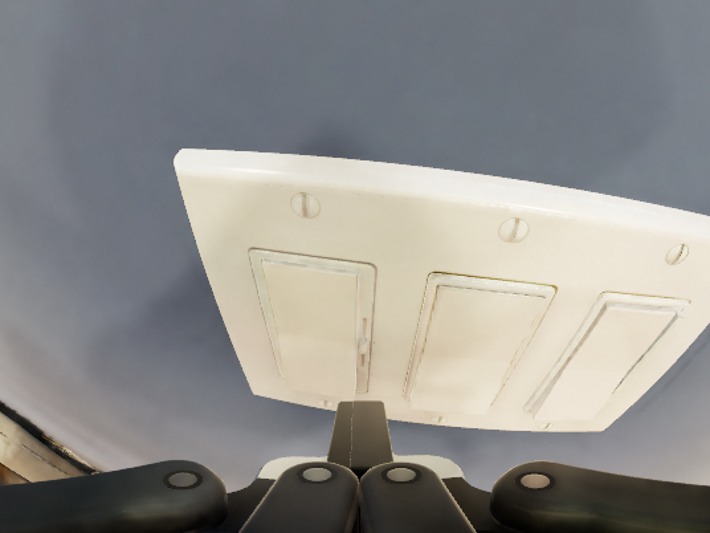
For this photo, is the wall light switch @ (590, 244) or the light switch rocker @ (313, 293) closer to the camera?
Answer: the wall light switch
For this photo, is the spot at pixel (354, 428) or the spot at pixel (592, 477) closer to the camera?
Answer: the spot at pixel (592, 477)
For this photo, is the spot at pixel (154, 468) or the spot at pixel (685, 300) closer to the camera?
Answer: the spot at pixel (154, 468)
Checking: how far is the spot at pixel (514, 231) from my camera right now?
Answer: about 8.0 cm
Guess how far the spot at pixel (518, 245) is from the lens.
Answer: about 8.3 cm
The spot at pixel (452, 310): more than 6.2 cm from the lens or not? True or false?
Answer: true
